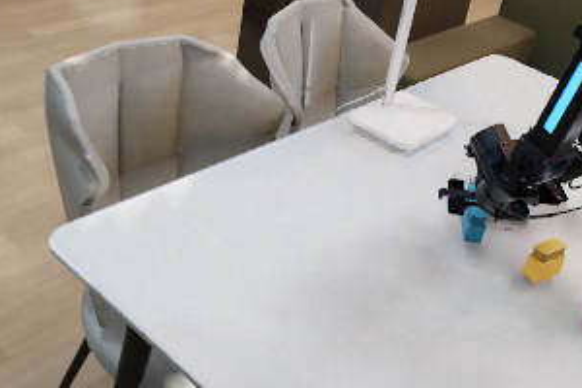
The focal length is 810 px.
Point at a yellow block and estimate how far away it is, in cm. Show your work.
Pixel: (540, 258)
Opposite edges: (537, 283), (552, 239)
Span in pixels = √((552 − 537)² + (283 − 239)²) = 46 px
Real span ≈ 7.7 cm
Depth = focal length × real span / span in pixels = 810 × 7.7 / 46 = 135.6 cm
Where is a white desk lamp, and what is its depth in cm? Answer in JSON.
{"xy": [404, 119], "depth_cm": 174.8}
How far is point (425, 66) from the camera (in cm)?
256.5
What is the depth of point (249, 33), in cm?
300.5
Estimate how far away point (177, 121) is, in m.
1.703
